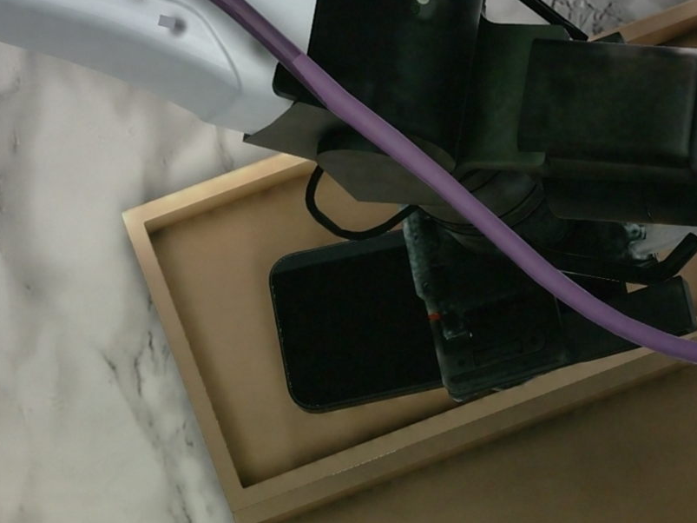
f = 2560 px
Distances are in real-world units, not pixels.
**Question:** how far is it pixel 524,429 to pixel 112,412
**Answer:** Looks like 0.185 metres.

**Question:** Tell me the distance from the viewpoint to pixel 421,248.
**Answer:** 1.000 metres, roughly.

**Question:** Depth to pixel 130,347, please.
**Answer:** The depth is 1.159 metres.

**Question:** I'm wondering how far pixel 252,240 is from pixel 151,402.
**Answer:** Looks like 0.086 metres.

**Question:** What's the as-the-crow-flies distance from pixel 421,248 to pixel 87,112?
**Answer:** Approximately 0.250 metres.

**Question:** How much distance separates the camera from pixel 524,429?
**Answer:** 1.136 metres from the camera.

